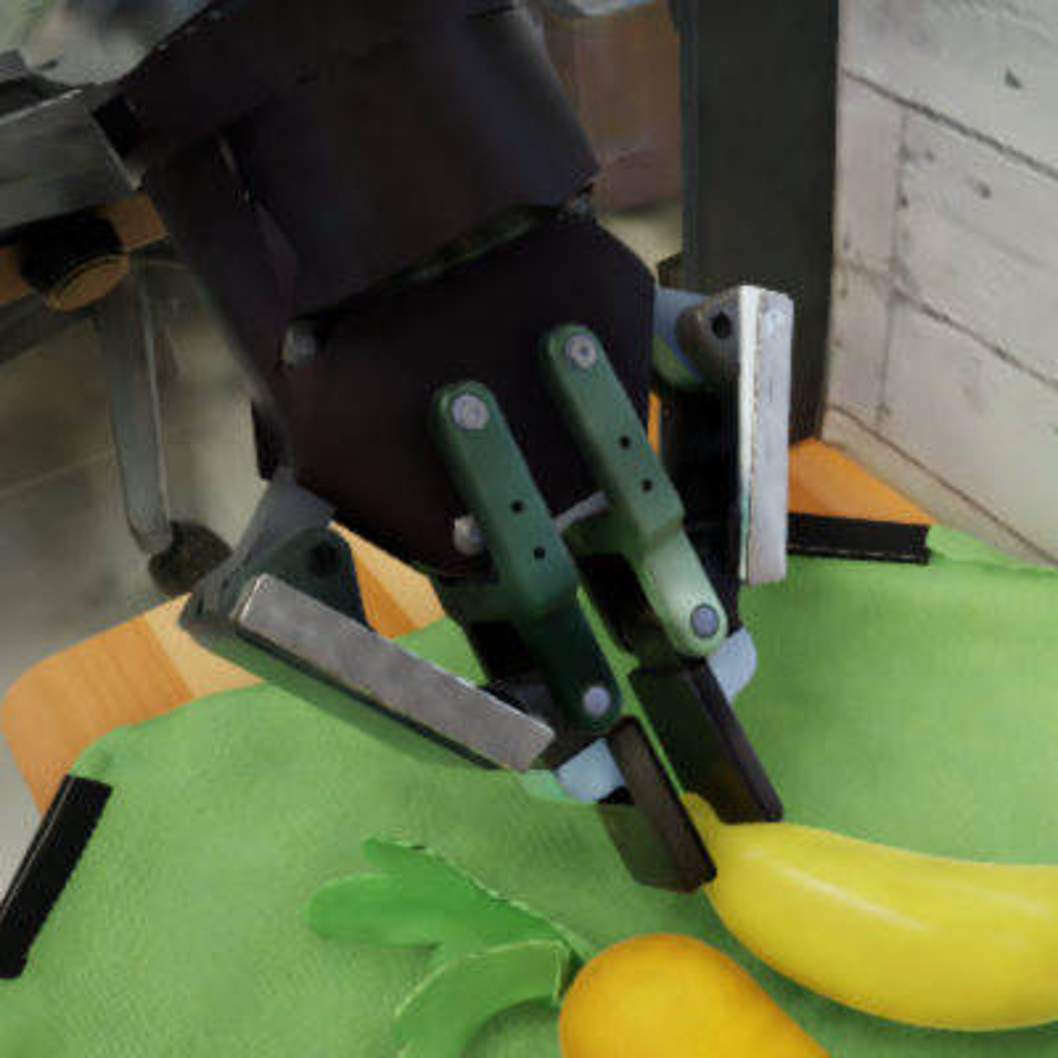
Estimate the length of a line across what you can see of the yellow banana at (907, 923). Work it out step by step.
True size ≈ 3.0 cm
Edge pixels: (890, 1018), (921, 854)
Apparent size = √((921 - 890)² + (1018 - 854)²) = 167 px
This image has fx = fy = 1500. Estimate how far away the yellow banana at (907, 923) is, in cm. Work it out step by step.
Distance = focal length · true size / apparent size = 1500 · 3.0 / 167 = 26.9 cm
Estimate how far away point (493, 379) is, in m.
0.27
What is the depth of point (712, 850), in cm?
29.0
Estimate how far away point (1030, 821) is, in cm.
34.3
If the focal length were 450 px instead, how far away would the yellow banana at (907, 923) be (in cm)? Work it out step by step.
Distance = focal length · true size / apparent size = 450 · 3.0 / 167 = 8.1 cm
